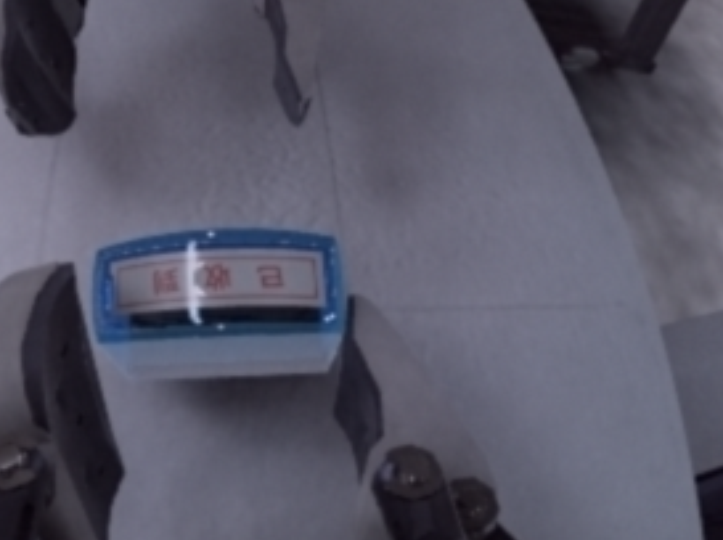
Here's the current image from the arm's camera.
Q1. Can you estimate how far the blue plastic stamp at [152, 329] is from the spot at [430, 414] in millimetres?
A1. 48 millimetres

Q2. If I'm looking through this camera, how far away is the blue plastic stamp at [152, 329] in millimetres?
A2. 101 millimetres

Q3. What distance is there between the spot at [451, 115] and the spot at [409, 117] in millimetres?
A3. 17 millimetres

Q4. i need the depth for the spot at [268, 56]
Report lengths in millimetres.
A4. 228 millimetres

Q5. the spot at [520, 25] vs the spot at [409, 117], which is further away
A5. The spot at [520, 25]

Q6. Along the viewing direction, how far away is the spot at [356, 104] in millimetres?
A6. 222 millimetres

